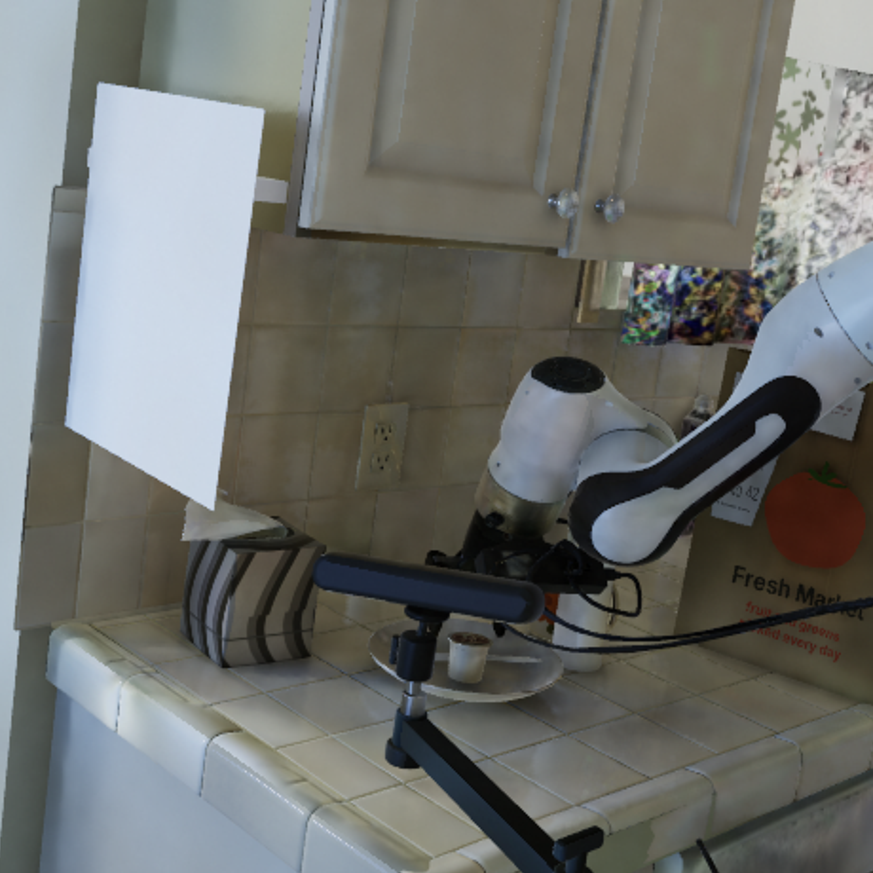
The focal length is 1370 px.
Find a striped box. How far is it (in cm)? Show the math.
Location: (241, 577)
Edges: (240, 666), (260, 529)
Apparent span = sqrt((260 - 240)^2 + (666 - 529)^2) = 138 px
Real span: about 14.5 cm
Depth = focal length * real span / apparent span = 1370 * 14.5 / 138 = 143.9 cm
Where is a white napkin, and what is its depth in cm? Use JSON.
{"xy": [217, 524], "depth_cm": 144.4}
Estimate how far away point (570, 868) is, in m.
0.816
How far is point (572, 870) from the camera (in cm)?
81.5
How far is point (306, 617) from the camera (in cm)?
149.1
